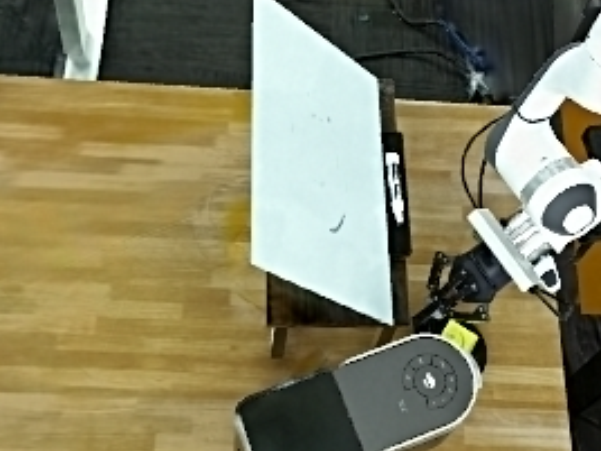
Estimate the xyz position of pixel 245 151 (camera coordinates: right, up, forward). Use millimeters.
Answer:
(-93, 128, 1689)

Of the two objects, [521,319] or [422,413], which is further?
[521,319]

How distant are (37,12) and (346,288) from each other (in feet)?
5.575

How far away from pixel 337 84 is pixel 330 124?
7.9 cm

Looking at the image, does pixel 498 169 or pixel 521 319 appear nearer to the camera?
pixel 498 169

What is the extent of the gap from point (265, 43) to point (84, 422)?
2.043 feet

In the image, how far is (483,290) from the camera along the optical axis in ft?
4.828

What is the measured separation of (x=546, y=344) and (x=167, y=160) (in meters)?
0.690

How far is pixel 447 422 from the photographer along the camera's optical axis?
1.209 meters

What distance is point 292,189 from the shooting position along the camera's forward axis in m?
1.249

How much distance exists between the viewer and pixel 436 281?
1.497 meters

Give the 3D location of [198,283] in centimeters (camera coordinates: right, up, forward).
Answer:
(-16.0, -9.0, 158.8)

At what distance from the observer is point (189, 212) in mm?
1637

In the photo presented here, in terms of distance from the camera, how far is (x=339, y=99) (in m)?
1.408

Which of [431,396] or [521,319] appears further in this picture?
[521,319]

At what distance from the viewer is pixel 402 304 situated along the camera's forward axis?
1386 mm

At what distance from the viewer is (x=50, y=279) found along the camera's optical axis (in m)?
1.576
